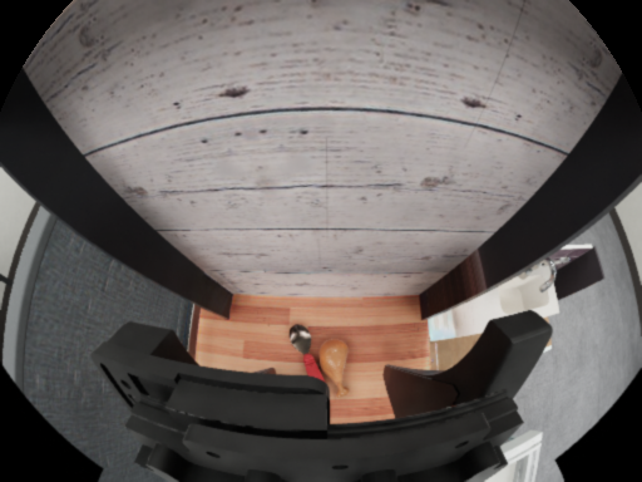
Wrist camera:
**Question:** Relative to the gripper, how far over to the left or right is the spoon located at (300, 340)? (in centimetres) No need to be exact.
**Answer:** Roughly 4cm to the left for the spoon located at (300, 340).

**Question:** What's the approach-axis offset to the spoon located at (300, 340) from the fingertips? (in centimetres) No need to be exact.
**Answer:** Close to 18cm.

**Question:** Please report the left/right offset of point (479, 162) from the gripper. (in centimetres) No need to be exact.
**Answer:** I'd say 9cm to the right.

**Question:** how much do we shift the wrist sideways to center the fingers on point (401, 201)
(in centimetres) No need to be exact.
**Answer:** Roughly 5cm to the right for point (401, 201).

**Question:** Work out where to send the fingers, relative to themselves, to reach point (325, 192). (in centimetres) No need to be exact.
**Answer:** That's 0cm to the left, 11cm up and 4cm forward.

**Question:** In the wrist image, what vertical offset does point (479, 162) have from the end effector's pointing axis? (in centimetres) No need to be exact.
**Answer:** Roughly 14cm up.

